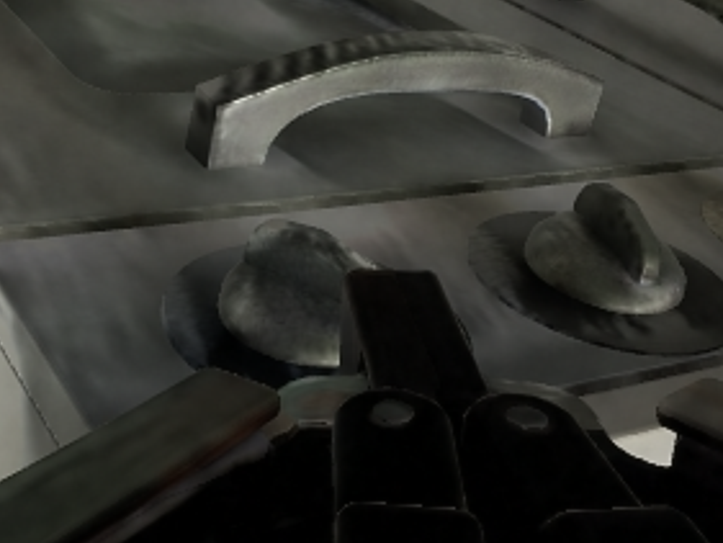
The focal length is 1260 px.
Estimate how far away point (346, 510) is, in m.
0.103
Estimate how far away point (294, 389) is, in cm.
14.0
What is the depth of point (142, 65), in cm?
37.1
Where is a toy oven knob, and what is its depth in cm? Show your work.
Position in the image: (598, 261)
Edge pixels: (566, 295), (651, 229)
Size in pixels = sqrt((651 - 566)^2 + (295 - 229)^2) = 108 px
Physical size ≈ 2.3 cm
Depth = focal length * physical size / size in pixels = 1260 * 2.3 / 108 = 26.8 cm
